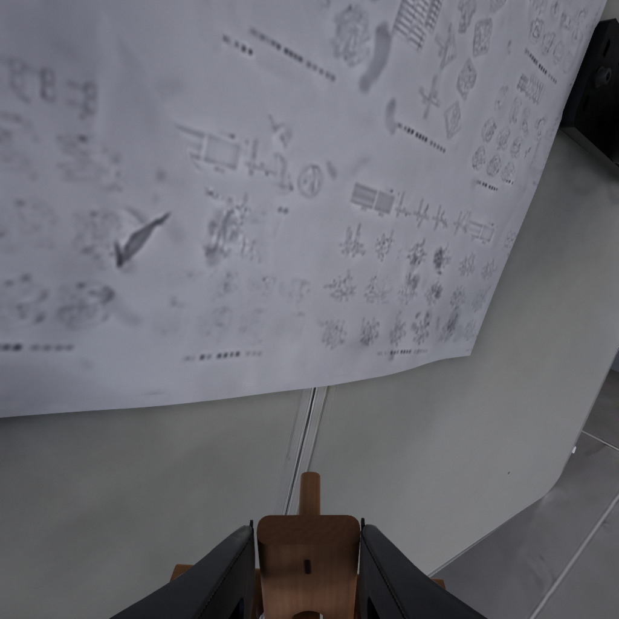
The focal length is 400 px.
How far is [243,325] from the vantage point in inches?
7.29

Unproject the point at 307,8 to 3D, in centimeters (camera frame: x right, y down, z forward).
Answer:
(-0.1, -11.7, 15.4)

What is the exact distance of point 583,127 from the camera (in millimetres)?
289

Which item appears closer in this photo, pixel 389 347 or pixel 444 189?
pixel 444 189

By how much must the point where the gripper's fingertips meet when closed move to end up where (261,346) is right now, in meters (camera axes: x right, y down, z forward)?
(-0.023, -0.048, 0.084)

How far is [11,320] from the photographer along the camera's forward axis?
130 millimetres

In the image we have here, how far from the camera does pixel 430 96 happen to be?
0.204m

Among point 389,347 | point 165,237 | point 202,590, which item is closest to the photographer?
point 202,590

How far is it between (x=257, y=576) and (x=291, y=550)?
0.141 ft

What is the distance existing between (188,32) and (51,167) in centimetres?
6.3

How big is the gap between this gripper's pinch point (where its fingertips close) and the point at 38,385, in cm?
10.8

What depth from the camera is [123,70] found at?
0.126 meters

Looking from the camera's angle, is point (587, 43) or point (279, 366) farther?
point (587, 43)

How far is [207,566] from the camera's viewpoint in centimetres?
8.2

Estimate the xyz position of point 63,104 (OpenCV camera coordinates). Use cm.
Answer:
(-7.5, -6.2, 12.1)

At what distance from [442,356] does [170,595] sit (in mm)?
265

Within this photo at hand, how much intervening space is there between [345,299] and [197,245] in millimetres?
92

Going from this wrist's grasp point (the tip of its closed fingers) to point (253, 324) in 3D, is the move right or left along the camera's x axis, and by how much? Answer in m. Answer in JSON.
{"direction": "left", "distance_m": 0.026}

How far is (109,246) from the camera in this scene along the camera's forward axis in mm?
140

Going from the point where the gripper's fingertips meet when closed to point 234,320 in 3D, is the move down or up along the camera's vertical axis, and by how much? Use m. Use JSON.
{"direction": "up", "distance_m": 0.062}

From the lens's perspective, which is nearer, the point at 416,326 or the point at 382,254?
the point at 382,254

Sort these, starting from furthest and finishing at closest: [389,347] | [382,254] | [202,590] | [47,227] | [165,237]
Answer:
[389,347]
[382,254]
[165,237]
[47,227]
[202,590]

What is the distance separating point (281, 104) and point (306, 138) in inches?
0.69

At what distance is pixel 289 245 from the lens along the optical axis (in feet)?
0.607

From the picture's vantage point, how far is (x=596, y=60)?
268 millimetres

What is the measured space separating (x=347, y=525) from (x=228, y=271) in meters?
0.108

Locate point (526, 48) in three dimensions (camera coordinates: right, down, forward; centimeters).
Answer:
(12.9, -15.5, 23.6)
